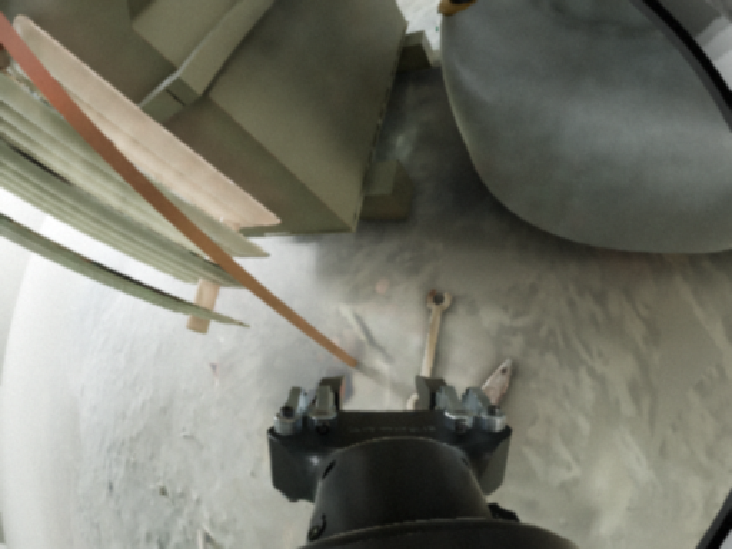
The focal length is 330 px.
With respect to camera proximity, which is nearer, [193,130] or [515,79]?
[515,79]

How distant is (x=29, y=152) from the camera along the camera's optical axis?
22.6cm

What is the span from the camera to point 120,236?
0.302 meters

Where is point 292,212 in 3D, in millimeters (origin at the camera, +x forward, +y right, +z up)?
(475, -109, 92)

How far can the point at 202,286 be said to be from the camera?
1.423ft

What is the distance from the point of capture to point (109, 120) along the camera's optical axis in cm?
25.8

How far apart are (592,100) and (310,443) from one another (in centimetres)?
31.1

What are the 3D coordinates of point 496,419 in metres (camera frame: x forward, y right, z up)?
(0.106, 0.048, -0.053)

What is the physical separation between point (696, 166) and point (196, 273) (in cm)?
56.4

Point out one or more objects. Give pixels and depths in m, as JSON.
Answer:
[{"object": "brown rod", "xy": [56, 96], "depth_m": 0.130}, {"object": "spanner", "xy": [428, 352], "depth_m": 0.448}]

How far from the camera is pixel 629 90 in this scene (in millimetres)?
187

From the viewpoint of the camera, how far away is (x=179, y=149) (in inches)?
12.09

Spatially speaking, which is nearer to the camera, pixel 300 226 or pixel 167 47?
pixel 167 47

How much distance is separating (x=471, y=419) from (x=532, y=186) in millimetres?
277

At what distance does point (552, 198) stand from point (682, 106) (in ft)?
0.555

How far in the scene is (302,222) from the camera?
502mm

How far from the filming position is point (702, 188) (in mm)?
176

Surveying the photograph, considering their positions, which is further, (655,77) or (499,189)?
(499,189)
